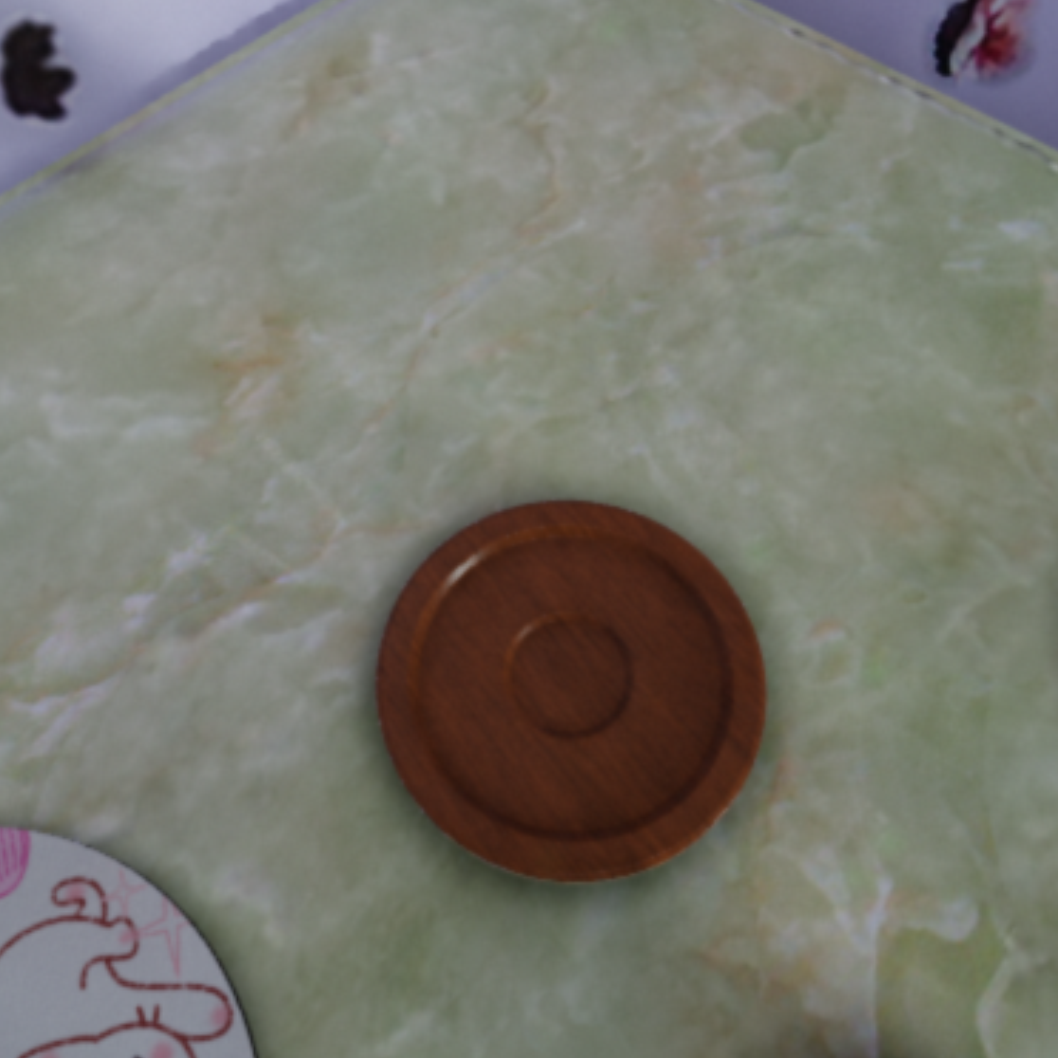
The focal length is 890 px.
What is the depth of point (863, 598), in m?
0.269
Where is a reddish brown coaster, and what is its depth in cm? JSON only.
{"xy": [575, 678], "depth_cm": 25.4}
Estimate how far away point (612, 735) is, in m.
0.244
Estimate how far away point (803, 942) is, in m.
0.226
